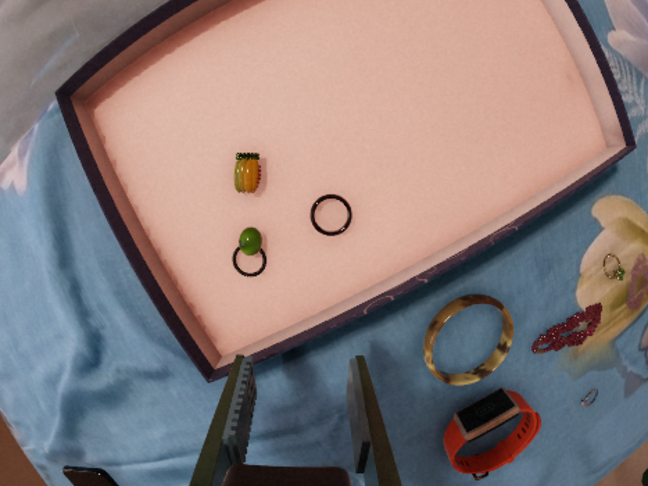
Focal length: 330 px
To center on the brown mottled bangle seen at x=491, y=365, the arm must translate right.
The side-to-side move that centers the gripper on the dark red beaded bracelet seen at x=562, y=340 is 7.6 in to the right.
For the arm to point straight at the orange ring seen at x=247, y=163, its up/down shift in the gripper's own frame is 3.5 in up.
For the TCP to aim directly at the orange smartwatch seen at x=508, y=400, the required in-plane correction is 5.5 in to the right and 2.3 in down.
The lateral shift required before the jaws line up with the spot at pixel x=351, y=174 is 1.0 in to the right.
Only counting the approach direction, the dark red beaded bracelet seen at x=562, y=340 is forward of the fingertip plane by 1.5 in.
The distance separating the spot at pixel x=210, y=285 from the fingertips is 3.0 in.
